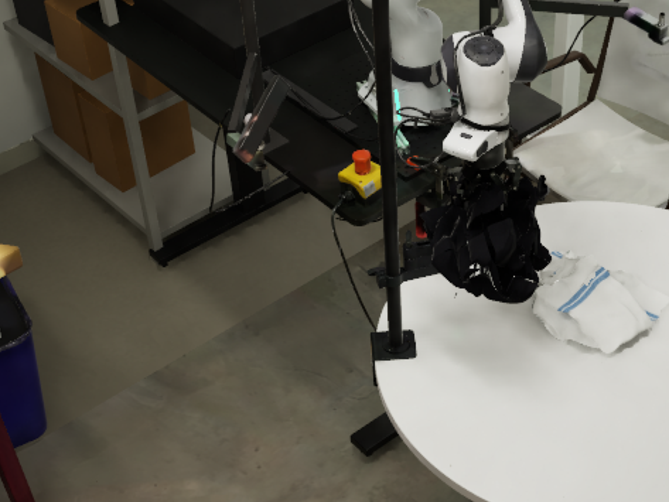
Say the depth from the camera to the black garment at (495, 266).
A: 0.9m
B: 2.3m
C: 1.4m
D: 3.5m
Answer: B
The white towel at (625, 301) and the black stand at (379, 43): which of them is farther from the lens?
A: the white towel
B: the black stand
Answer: A
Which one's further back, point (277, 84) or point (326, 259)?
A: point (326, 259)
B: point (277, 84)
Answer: A
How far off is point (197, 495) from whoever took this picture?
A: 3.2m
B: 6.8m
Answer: A
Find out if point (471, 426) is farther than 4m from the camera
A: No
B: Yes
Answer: A
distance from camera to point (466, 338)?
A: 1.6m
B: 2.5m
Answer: B
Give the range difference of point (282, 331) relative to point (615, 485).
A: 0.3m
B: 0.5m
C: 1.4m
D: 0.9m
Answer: C
